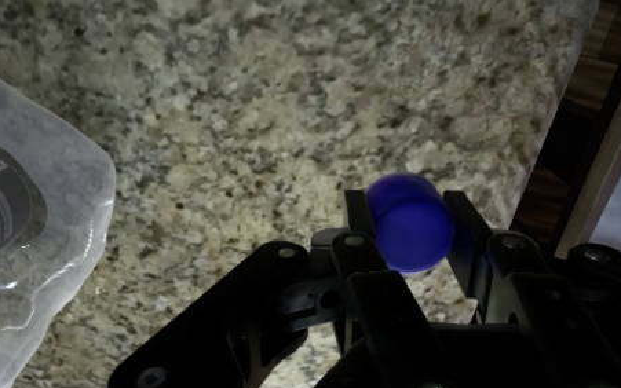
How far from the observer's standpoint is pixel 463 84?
0.844 ft

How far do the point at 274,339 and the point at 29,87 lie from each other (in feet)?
0.763

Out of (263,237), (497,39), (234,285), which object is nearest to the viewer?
(234,285)

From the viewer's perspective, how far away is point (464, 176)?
279 mm

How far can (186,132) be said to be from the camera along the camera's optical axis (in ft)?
0.889

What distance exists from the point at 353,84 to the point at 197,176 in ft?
0.364

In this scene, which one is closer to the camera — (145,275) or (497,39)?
(497,39)

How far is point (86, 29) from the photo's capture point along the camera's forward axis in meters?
0.248

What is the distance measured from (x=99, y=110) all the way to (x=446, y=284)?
0.811 feet

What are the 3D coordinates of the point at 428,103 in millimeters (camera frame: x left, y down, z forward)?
(-68, -53, 262)

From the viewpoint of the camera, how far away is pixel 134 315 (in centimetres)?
32.5

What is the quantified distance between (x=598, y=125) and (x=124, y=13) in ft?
1.181

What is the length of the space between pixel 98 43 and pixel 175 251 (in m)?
0.137

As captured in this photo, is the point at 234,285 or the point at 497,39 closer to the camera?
the point at 234,285

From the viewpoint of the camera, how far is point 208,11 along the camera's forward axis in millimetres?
243

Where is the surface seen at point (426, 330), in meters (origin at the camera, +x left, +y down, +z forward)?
(-0.021, 0.025, 0.084)

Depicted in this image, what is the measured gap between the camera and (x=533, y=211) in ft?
4.256

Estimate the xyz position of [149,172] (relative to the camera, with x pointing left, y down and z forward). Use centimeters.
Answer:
(10.1, -1.4, 28.2)

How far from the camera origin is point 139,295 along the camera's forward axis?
31.8 centimetres

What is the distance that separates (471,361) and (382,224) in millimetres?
66

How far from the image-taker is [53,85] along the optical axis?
261 mm

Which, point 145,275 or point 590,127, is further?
point 590,127

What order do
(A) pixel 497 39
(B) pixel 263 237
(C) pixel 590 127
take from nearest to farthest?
(A) pixel 497 39
(B) pixel 263 237
(C) pixel 590 127
